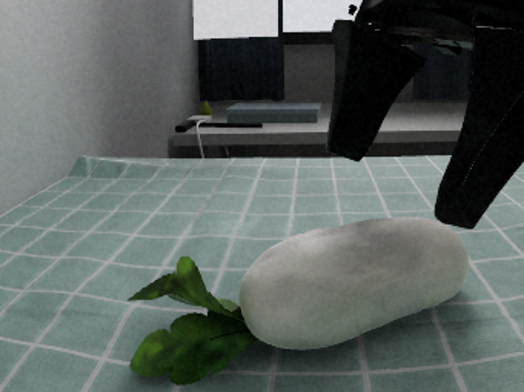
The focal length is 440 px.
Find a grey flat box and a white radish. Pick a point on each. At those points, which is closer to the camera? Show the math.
Grey flat box: at (308, 116), depth ≈ 93.9 cm
White radish: at (306, 274), depth ≈ 16.8 cm
Comparison: 16.8 < 93.9
Closer: white radish
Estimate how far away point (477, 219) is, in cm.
16.4
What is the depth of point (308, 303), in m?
0.16
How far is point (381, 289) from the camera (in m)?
0.17
